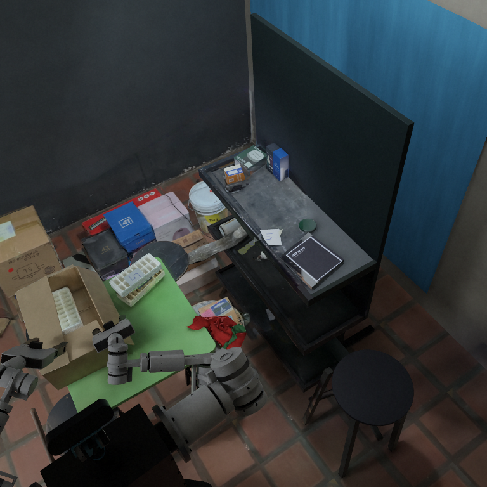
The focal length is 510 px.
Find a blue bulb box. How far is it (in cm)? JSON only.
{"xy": [281, 167], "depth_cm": 242.2}
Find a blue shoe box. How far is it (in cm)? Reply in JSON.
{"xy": [123, 219], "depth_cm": 332.1}
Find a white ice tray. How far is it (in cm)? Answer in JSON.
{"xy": [144, 262], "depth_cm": 251.4}
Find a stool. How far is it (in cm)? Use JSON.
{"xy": [372, 384], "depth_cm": 217.2}
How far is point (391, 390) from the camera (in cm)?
214.9
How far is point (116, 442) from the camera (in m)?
1.288
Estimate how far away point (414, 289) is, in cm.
317.0
